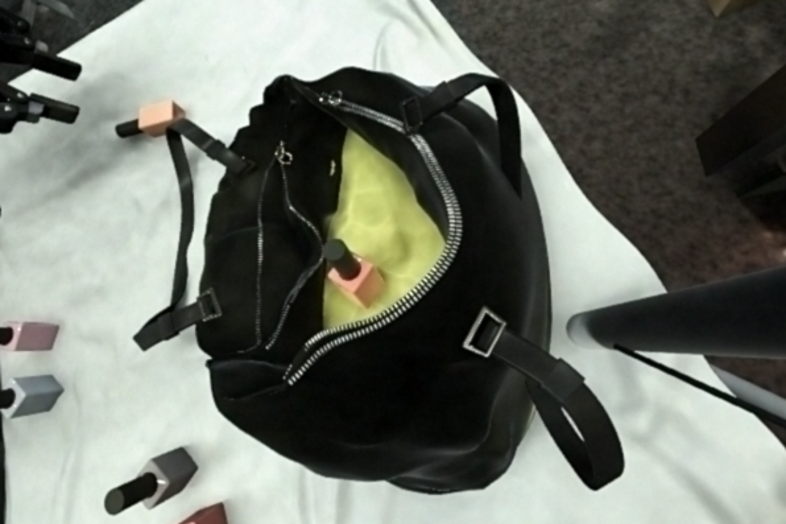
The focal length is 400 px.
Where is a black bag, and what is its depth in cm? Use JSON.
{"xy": [410, 416], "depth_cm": 20.3}
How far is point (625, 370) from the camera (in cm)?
29.0
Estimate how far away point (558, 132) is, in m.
1.17
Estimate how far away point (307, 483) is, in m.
0.33
